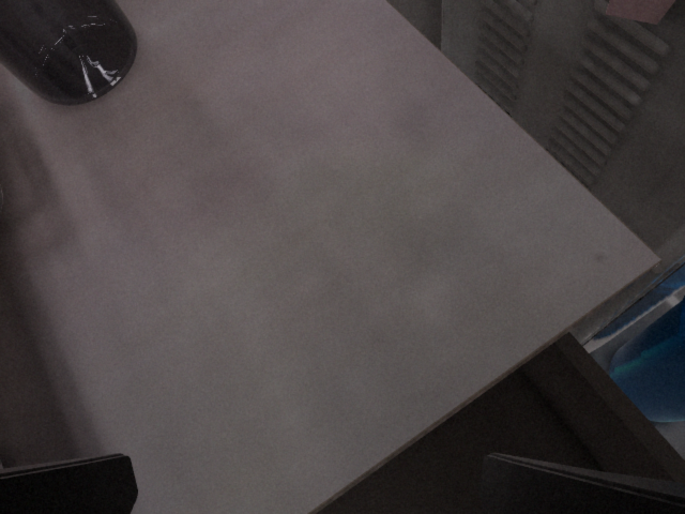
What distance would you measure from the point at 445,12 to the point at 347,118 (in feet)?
0.762

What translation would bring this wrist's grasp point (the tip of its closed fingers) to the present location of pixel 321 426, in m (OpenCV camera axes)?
(-0.001, 0.023, 0.096)

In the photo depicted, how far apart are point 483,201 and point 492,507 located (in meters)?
0.152

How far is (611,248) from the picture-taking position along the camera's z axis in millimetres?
209

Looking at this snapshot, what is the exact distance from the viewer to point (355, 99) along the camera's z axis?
260mm

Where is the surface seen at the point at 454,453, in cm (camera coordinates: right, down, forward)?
(7.6, 13.4, 34.2)

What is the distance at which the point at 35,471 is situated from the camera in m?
0.074

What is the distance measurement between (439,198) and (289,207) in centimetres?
7.1

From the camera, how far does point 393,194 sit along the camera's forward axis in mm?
236

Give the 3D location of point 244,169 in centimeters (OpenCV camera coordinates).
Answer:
(-5.0, -4.4, 25.6)

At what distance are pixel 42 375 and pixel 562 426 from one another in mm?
311

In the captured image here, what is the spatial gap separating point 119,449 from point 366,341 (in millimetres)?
115

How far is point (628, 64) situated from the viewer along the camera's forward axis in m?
0.291

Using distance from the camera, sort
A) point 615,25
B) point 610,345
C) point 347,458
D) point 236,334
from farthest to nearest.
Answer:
point 610,345 > point 615,25 > point 236,334 > point 347,458

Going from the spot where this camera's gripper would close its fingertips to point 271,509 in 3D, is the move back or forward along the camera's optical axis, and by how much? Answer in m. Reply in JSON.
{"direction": "forward", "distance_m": 0.088}

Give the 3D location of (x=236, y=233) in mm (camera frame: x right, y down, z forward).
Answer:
(-51, -11, 243)

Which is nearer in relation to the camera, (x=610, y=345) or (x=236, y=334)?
(x=236, y=334)

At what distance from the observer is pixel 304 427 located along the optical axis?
0.204 meters

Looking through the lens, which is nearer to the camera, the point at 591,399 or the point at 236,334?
the point at 236,334

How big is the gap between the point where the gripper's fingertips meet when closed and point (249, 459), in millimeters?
107

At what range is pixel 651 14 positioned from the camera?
0.744 ft

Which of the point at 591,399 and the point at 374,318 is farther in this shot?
the point at 591,399

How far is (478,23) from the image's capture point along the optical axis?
393 mm

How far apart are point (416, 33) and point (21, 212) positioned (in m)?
0.233

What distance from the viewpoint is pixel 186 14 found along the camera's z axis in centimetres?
30.6

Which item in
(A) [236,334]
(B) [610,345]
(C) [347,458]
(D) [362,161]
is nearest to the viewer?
(C) [347,458]

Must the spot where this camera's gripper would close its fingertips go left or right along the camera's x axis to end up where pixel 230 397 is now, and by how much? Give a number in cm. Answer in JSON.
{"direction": "left", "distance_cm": 4.0}
